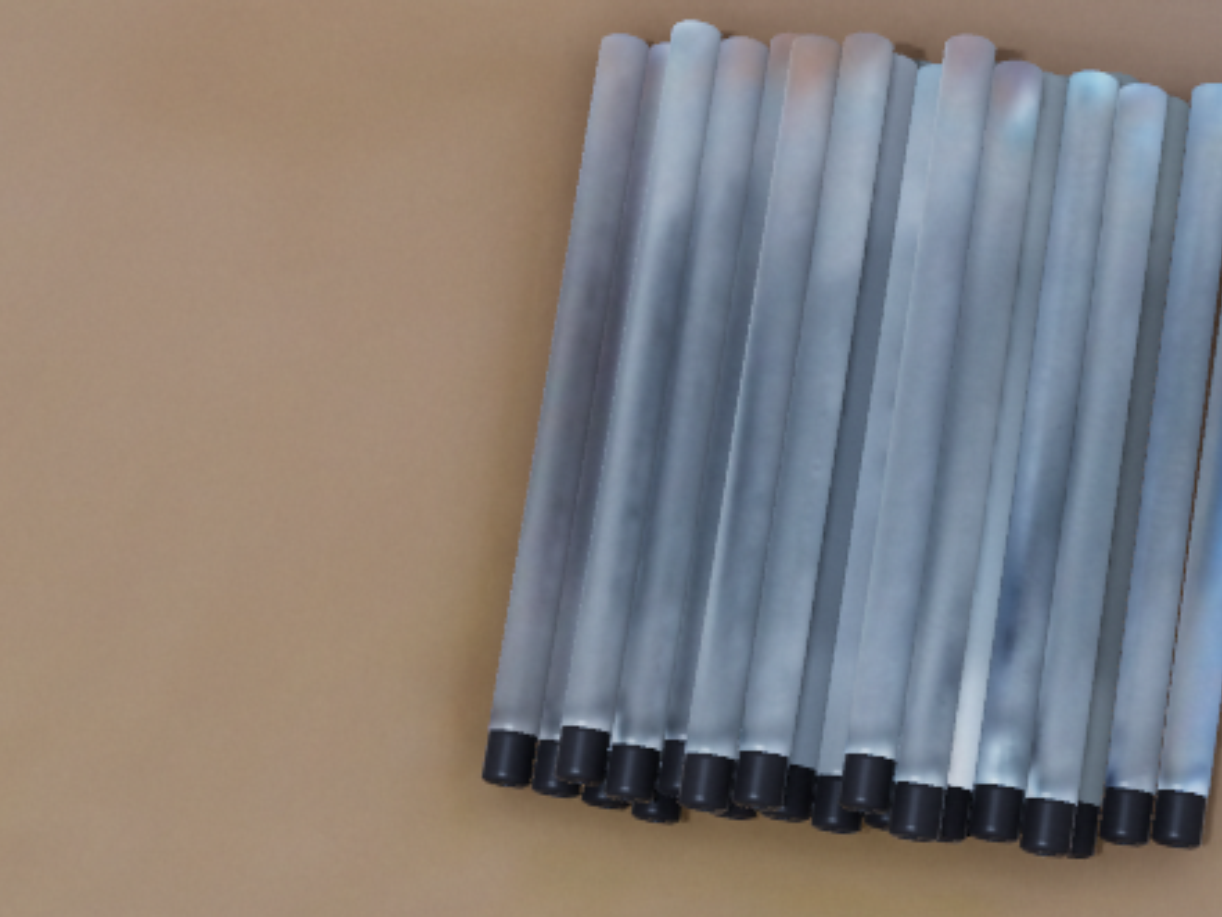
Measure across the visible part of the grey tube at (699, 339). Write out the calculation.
True size ≈ 14.6 cm
Edge pixels: (627, 800), (747, 36)
Size in pixels = sqrt((747 - 627)^2 + (800 - 36)^2) = 773 px
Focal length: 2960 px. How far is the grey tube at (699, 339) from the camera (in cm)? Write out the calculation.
Depth = focal length * true size / size in pixels = 2960 * 14.6 / 773 = 55.9 cm
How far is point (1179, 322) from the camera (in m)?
0.555
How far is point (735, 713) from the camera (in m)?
0.531
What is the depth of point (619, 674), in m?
0.542
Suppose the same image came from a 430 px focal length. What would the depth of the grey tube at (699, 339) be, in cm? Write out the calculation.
Depth = focal length * true size / size in pixels = 430 * 14.6 / 773 = 8.1 cm
